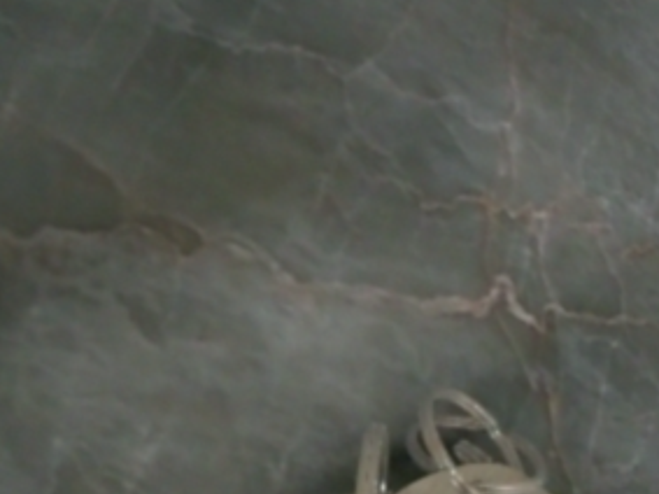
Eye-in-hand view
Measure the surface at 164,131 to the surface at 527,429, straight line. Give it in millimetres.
About 84 mm apart.
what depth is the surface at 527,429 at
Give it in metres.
The depth is 0.138 m.
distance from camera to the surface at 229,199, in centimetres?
Maybe 12.2 cm.
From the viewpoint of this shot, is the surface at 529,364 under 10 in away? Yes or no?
yes
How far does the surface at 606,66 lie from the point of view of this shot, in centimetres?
That's 14.7 cm.
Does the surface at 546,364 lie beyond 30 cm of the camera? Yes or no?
no
